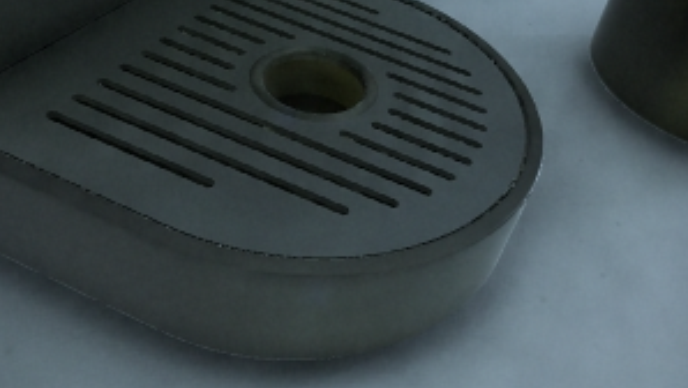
So which is further, the surface at (75, 12) or the surface at (287, 266)?
A. the surface at (75, 12)
B. the surface at (287, 266)
A. the surface at (75, 12)

Could you check which is nearer to the camera, the surface at (663, 195) or the surface at (54, 135)?
A. the surface at (663, 195)
B. the surface at (54, 135)
B. the surface at (54, 135)

Ranking the surface at (190, 317) and the surface at (81, 35) by distance from the camera, which comes out farther?
A. the surface at (81, 35)
B. the surface at (190, 317)
A. the surface at (81, 35)

Give the depth of the surface at (86, 95) relative to the camera.
A. 4.7 inches
B. 2.2 inches
A. 4.7 inches

